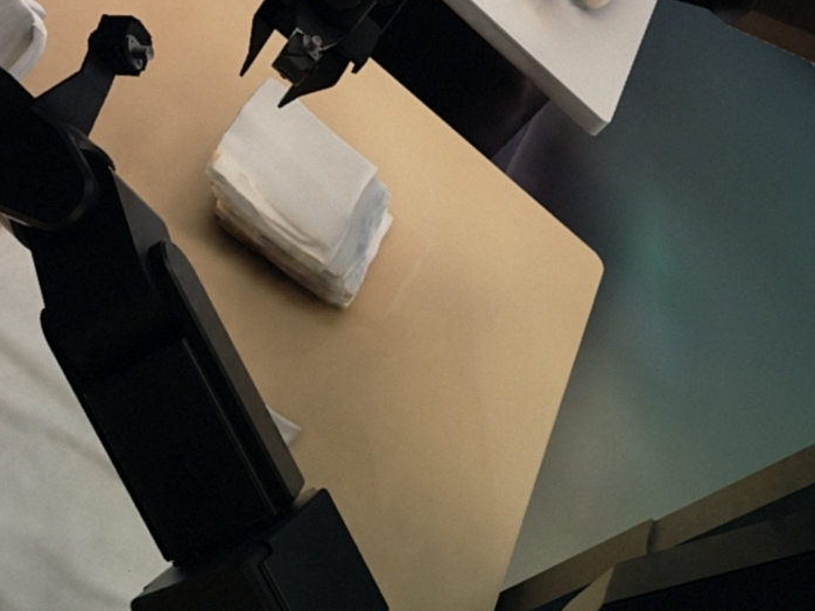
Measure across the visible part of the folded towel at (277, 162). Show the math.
True span ~ 14.8 cm
Opposite edges: (232, 122), (349, 226)
Apparent span = sqrt((349 - 232)**2 + (226 - 122)**2) = 157 px
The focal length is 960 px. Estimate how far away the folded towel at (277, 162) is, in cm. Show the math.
Depth = focal length * true span / apparent span = 960 * 14.8 / 157 = 90.5 cm
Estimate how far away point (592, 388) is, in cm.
241.2
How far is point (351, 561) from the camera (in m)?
0.508
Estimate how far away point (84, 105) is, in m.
0.567
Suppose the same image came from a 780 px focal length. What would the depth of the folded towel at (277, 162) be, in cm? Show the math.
Depth = focal length * true span / apparent span = 780 * 14.8 / 157 = 73.5 cm
